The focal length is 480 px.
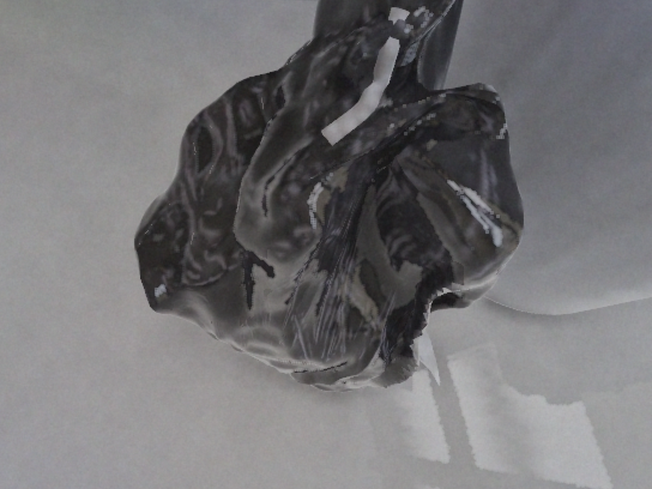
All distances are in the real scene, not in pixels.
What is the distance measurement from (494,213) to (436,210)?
13 mm

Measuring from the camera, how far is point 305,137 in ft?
0.361

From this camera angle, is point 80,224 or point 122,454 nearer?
point 122,454

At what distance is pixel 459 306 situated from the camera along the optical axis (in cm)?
14.4

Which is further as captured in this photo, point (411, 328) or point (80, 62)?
point (80, 62)

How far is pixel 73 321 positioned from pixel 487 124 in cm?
19.8

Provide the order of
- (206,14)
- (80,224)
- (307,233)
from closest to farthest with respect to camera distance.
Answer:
(307,233) < (80,224) < (206,14)

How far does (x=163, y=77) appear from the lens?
0.897 ft

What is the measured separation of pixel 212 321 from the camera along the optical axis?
0.536 ft

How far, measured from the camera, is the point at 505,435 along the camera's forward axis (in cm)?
25.4

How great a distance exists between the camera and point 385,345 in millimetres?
165

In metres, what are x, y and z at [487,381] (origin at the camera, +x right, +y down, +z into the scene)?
(0.090, 0.076, 0.262)

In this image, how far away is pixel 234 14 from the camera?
30.1cm

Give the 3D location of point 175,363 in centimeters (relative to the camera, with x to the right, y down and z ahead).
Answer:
(-7.1, 5.7, 22.4)

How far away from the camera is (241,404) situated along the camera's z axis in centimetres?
22.5

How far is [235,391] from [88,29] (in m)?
0.217

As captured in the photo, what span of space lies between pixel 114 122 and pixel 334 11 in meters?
0.174
